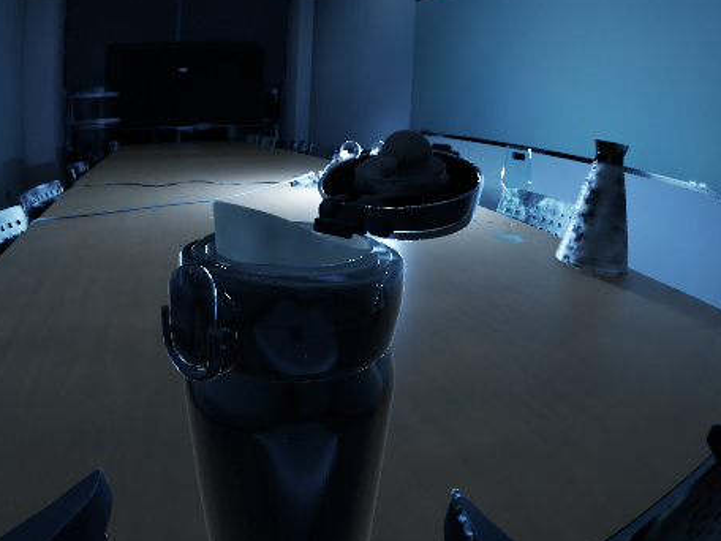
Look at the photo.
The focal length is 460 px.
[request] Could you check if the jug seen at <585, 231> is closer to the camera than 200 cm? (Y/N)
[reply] Y
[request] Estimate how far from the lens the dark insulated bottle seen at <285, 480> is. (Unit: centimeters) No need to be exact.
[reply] 11 cm
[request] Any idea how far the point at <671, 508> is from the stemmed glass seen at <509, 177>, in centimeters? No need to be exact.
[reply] 78 cm
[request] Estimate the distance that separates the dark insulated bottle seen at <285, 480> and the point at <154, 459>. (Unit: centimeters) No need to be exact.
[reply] 25 cm
